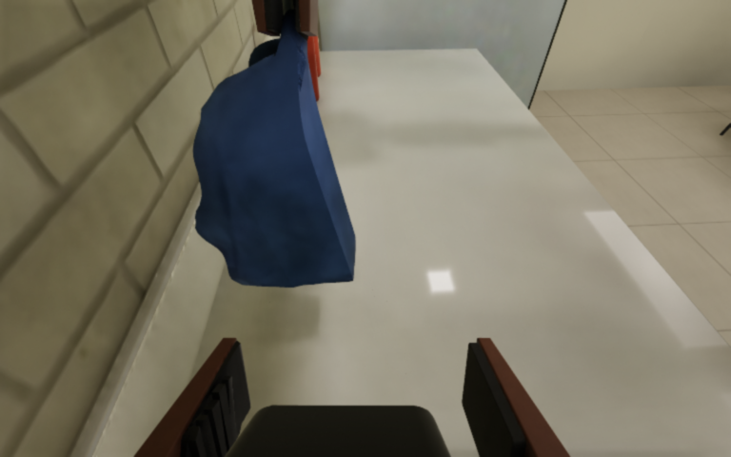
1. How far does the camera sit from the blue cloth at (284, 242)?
26.3 centimetres
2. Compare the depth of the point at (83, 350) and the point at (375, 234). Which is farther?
the point at (375, 234)
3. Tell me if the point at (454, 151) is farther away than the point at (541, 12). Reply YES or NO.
NO
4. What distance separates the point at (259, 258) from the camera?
27.3 centimetres
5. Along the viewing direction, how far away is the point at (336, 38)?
111.9 centimetres
